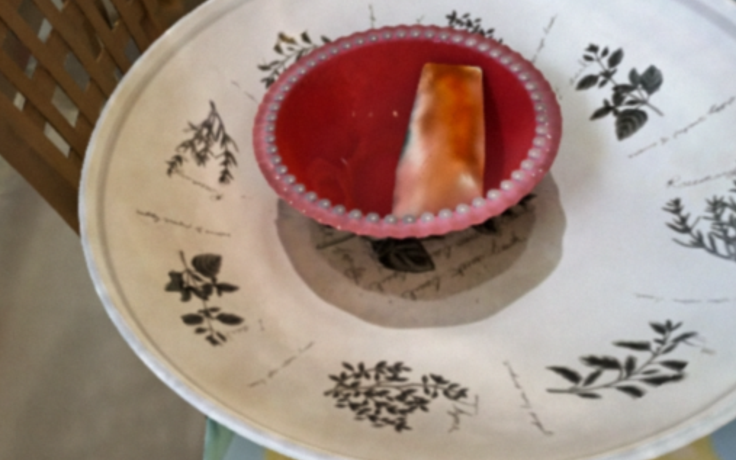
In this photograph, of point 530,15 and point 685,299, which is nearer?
point 685,299

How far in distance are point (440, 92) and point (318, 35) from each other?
0.107 metres

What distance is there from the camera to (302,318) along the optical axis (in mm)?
292

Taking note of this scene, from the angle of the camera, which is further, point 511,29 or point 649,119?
point 511,29

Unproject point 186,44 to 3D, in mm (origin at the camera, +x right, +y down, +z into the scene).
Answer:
(-104, -107, 348)

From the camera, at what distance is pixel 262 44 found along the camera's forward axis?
0.377m

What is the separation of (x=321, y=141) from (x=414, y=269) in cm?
9.0

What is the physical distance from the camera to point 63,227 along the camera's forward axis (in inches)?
53.22

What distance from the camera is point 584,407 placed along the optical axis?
23.6 centimetres

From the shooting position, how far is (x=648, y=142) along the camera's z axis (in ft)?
1.096

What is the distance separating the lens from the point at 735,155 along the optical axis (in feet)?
0.989

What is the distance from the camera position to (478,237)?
32.6 cm

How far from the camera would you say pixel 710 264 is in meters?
0.276

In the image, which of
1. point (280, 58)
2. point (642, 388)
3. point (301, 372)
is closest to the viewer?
point (642, 388)

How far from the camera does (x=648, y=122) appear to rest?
33.9cm

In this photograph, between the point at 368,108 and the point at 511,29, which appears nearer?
the point at 368,108

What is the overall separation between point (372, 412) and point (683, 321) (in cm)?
12.9

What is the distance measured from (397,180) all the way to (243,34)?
14.8 cm

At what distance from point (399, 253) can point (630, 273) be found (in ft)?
0.348

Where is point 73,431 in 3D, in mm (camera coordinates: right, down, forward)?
(-528, 362, 1057)

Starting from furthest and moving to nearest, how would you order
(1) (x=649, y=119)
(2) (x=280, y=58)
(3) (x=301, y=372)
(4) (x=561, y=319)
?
(2) (x=280, y=58) → (1) (x=649, y=119) → (4) (x=561, y=319) → (3) (x=301, y=372)

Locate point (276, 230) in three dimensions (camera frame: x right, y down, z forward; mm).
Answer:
(-50, 0, 332)
